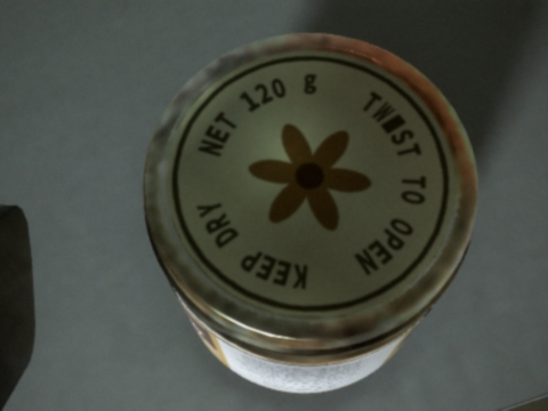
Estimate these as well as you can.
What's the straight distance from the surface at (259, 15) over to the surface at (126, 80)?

55 mm

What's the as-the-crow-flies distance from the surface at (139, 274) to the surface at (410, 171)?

117 mm

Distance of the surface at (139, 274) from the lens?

248 mm

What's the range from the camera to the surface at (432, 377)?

236 mm

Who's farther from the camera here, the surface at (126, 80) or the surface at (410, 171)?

the surface at (126, 80)

